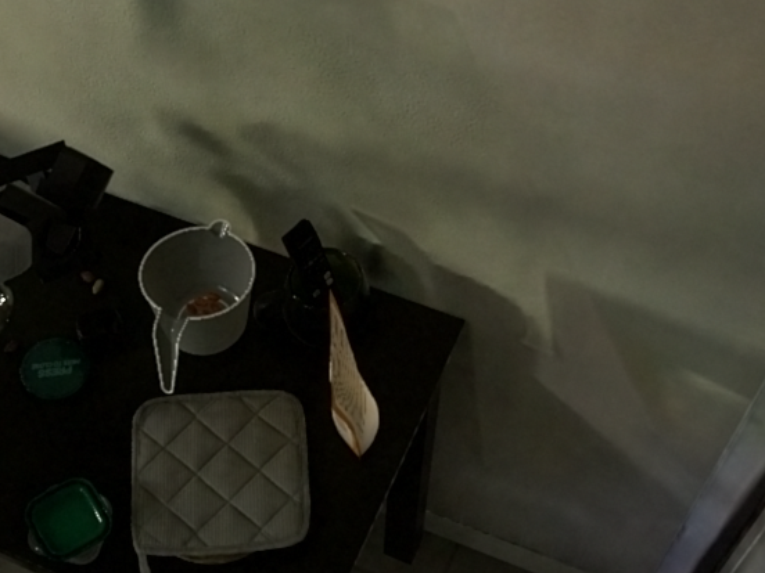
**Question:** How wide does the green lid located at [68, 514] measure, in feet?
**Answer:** 0.3

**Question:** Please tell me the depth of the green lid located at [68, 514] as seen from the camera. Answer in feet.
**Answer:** 5.6

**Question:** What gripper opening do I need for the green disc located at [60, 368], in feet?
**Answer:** 0.3

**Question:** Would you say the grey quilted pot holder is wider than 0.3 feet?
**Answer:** Yes.

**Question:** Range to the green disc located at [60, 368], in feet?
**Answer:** 6.0

